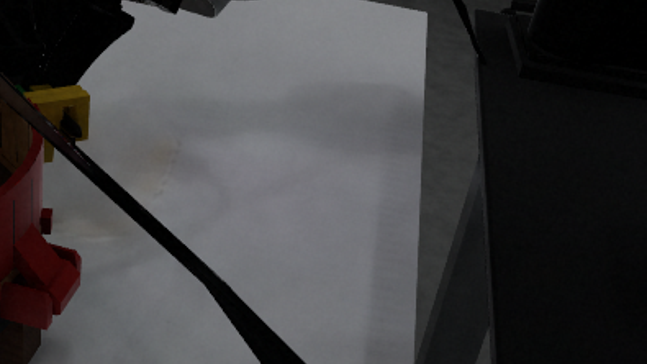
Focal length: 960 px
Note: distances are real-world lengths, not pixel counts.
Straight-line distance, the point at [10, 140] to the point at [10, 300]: 11cm.
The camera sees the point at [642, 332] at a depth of 49cm.
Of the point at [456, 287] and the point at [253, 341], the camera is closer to the point at [253, 341].
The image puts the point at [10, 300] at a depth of 47cm.
